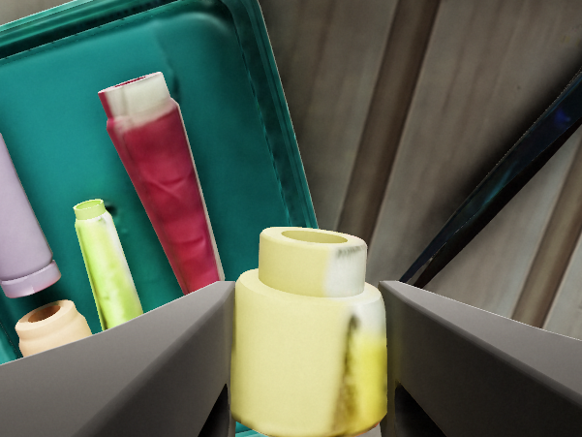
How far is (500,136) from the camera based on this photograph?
5.83 inches

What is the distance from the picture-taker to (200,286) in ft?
0.439

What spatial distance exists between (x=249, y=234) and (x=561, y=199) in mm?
86

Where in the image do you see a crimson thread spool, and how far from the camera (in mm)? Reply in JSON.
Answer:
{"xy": [149, 153], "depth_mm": 120}

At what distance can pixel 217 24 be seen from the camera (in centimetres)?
12.8

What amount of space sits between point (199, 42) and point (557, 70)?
9.0 cm

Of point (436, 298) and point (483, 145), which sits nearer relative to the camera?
point (436, 298)

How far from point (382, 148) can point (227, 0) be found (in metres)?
0.054

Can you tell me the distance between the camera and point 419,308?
0.054m

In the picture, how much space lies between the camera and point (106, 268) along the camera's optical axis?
0.135 metres

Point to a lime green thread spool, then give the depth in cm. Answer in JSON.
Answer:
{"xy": [97, 223], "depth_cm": 13.2}

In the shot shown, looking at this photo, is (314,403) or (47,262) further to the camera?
(47,262)

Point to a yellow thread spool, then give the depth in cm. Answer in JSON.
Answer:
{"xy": [308, 288], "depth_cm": 6.6}

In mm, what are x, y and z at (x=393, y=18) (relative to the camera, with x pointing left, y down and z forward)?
(-25, -49, 138)

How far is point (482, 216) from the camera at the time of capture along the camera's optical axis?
0.492ft

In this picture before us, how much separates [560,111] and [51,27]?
0.411 feet

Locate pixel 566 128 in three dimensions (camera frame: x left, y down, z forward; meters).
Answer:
(-0.069, -0.022, 0.140)

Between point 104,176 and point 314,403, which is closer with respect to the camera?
point 314,403

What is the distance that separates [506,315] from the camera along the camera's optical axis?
6.52 inches

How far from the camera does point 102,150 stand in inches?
5.38
